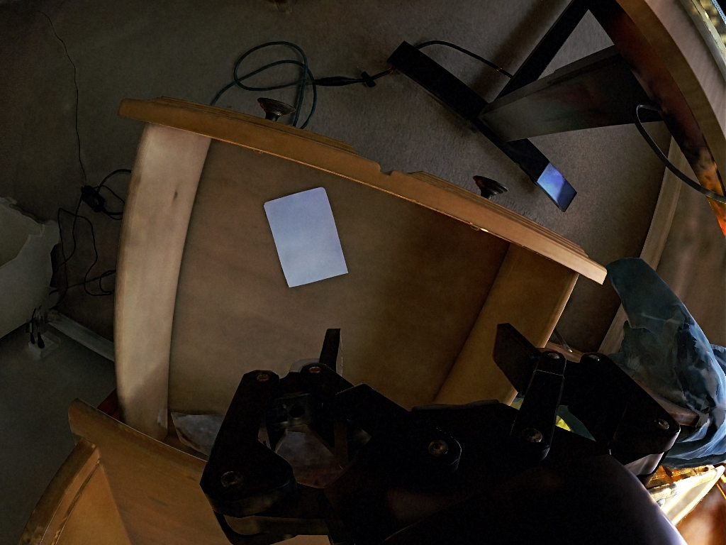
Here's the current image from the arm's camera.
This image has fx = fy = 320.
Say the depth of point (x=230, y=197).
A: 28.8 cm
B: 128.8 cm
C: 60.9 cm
A
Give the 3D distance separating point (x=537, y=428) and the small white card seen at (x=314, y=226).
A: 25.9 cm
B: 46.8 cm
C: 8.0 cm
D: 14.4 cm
A
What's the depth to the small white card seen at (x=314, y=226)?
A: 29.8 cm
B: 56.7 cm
A
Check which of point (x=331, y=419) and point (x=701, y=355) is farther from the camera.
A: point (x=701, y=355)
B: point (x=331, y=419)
A
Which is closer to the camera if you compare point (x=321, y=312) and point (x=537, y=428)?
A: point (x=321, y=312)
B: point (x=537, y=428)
B
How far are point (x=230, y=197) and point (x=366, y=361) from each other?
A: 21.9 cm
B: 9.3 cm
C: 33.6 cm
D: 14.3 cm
A
